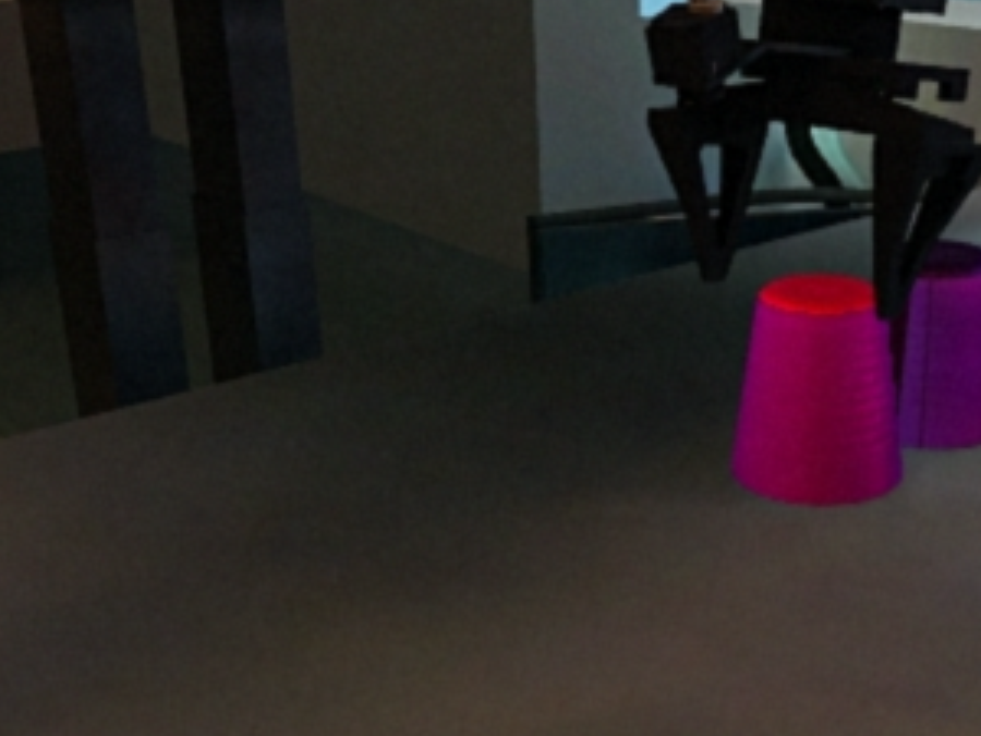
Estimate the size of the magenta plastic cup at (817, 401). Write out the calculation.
True size ≈ 9.9 cm
Opposite edges: (817, 275), (817, 506)
Size in pixels = 506 - 275 = 231 px
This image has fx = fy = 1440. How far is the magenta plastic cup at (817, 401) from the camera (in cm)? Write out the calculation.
Depth = focal length · true size / size in pixels = 1440 · 9.9 / 231 = 61.7 cm
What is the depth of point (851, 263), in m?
0.953
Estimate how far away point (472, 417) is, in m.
0.700
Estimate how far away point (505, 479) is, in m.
0.630
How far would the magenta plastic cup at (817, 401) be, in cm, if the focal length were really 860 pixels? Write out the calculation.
Depth = focal length · true size / size in pixels = 860 · 9.9 / 231 = 36.9 cm
